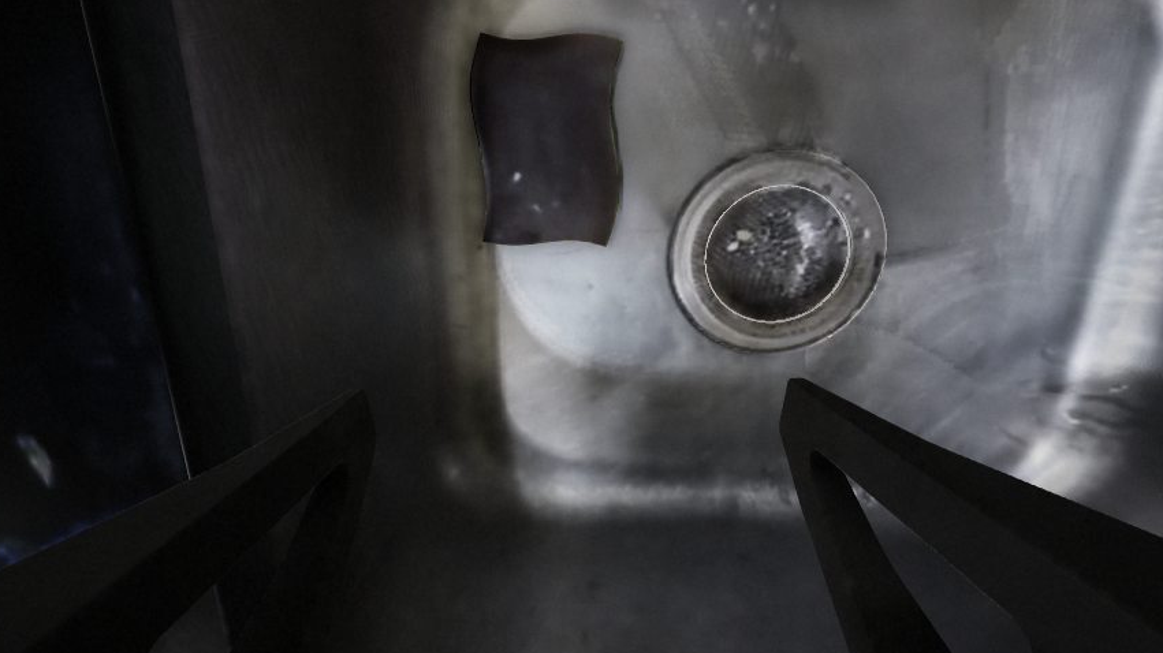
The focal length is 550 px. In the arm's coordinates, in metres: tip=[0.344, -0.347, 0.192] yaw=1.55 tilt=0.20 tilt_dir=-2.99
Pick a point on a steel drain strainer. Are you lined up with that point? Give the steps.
Steel drain strainer: at (741, 237)
Going straight down, the gripper lands at: (584, 227)
Gap right in the picture ≈ 0.092 m
Gap up in the picture ≈ -0.013 m
Picture right, in the arm's axes = (cos(yaw), sin(yaw)) = (cos(1.55), sin(1.55)) = (0.021, 1.000)
Picture up, in the arm's axes = (-sin(yaw), cos(yaw)) = (-1.000, 0.021)
Move = gap right × picture right + gap up × picture up = 0.092 × (0.021, 1.000) + (-0.013) × (-1.000, 0.021) = (0.015, 0.092) m
Target = tip + move = (0.344, -0.347) + (0.015, 0.092) = (0.359, -0.255) m
Distance to move = √(0.015² + 0.092²) = 0.093 m
Lined up (within 0.02 m)? 0.093 ≥ 0.02, so no
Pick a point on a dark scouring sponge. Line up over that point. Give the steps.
Dark scouring sponge: at (536, 176)
Going straight down, the gripper lands at: (584, 227)
Gap right in the picture ≈ -0.025 m
Gap up in the picture ≈ 0.027 m
Picture right, in the arm's axes = (cos(yaw), sin(yaw)) = (cos(1.55), sin(1.55)) = (0.021, 1.000)
Picture up, in the arm's axes = (-sin(yaw), cos(yaw)) = (-1.000, 0.021)
Move = gap right × picture right + gap up × picture up = -0.025 × (0.021, 1.000) + 0.027 × (-1.000, 0.021) = (-0.028, -0.024) m
Target = tip + move = (0.344, -0.347) + (-0.028, -0.024) = (0.316, -0.371) m
Distance to move = √((-0.028)² + (-0.024)²) = 0.037 m
Already lined up (within 0.02 m)? 0.037 ≥ 0.02, so no
